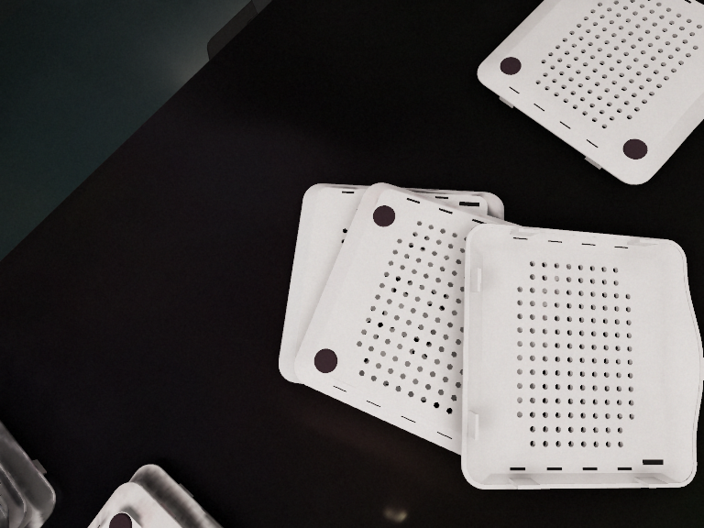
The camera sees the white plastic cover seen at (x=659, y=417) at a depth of 0.162 metres.
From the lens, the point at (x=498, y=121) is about 0.206 metres away.
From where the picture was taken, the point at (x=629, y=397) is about 0.161 metres away.
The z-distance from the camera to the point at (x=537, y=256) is 0.162 metres.
